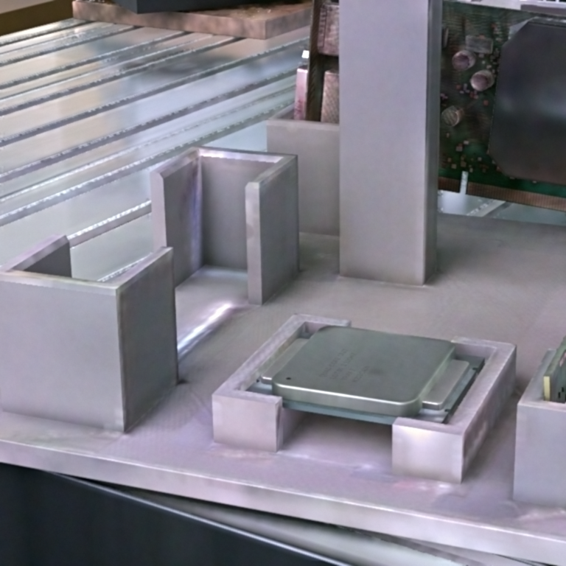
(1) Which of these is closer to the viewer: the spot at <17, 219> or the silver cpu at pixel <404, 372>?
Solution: The silver cpu at pixel <404, 372> is nearer.
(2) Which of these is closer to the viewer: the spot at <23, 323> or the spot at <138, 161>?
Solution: The spot at <23, 323> is nearer.
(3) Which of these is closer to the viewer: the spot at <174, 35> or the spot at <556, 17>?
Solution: The spot at <556, 17> is nearer.
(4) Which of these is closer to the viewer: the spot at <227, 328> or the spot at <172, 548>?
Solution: The spot at <172, 548> is nearer.
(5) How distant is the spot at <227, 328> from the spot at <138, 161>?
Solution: They're about 8.7 inches apart.
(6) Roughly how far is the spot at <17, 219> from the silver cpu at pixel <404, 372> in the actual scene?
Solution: ~10.2 inches
